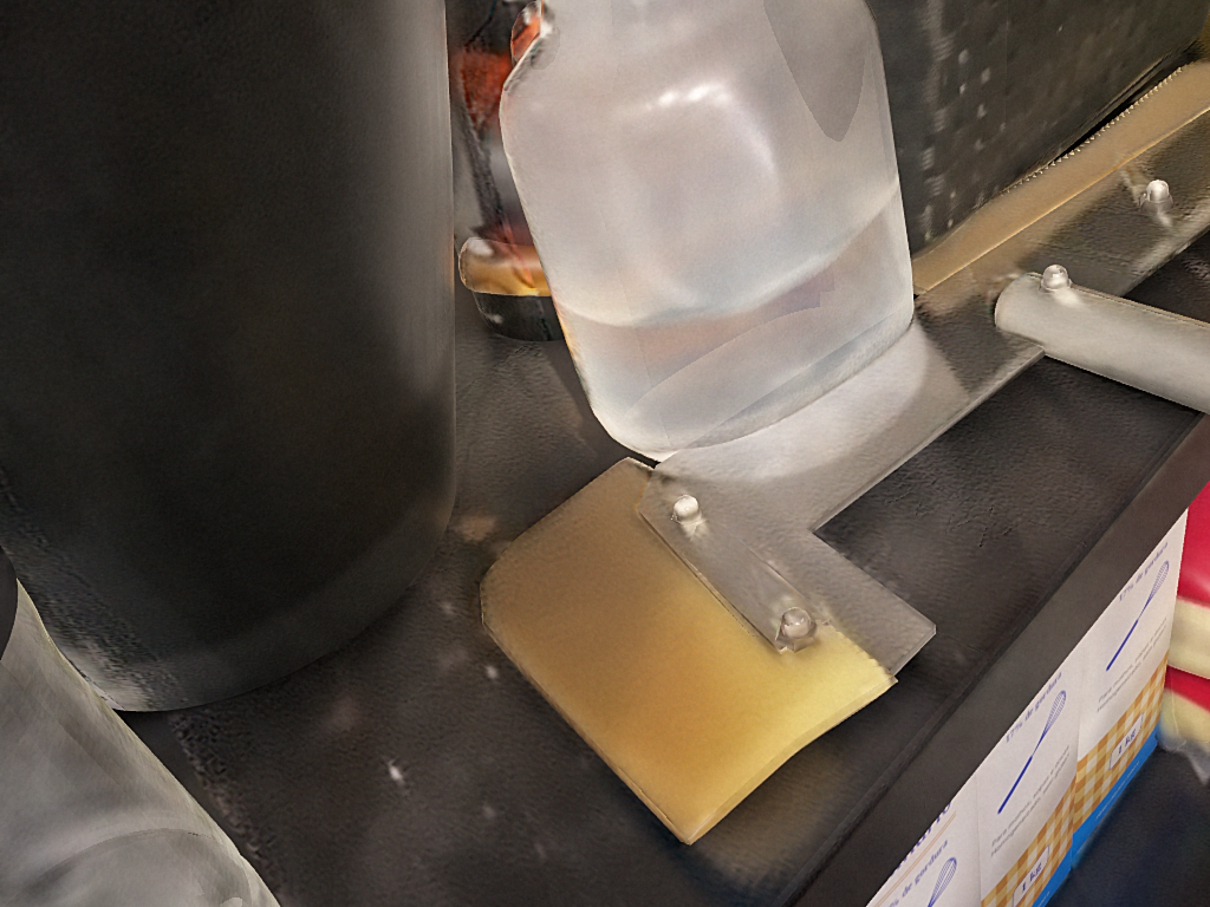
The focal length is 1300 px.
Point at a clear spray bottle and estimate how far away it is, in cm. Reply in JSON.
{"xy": [682, 215], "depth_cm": 27.1}
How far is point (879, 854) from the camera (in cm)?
23.9
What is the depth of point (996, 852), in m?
0.455
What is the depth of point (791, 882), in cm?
22.0
